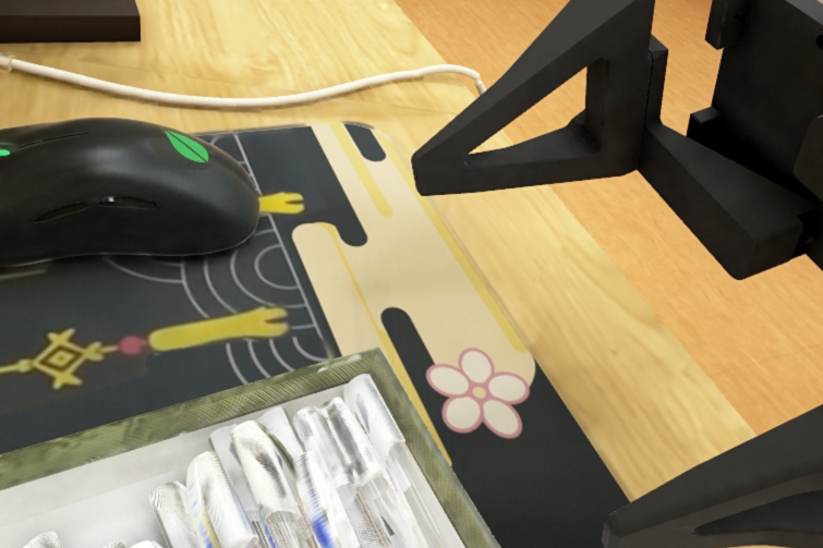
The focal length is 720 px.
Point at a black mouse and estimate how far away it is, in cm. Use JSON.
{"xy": [39, 219], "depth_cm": 26.2}
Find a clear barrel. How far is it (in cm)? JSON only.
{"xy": [342, 539], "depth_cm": 18.8}
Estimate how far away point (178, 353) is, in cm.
25.7
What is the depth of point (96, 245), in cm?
27.9
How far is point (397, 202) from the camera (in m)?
0.349
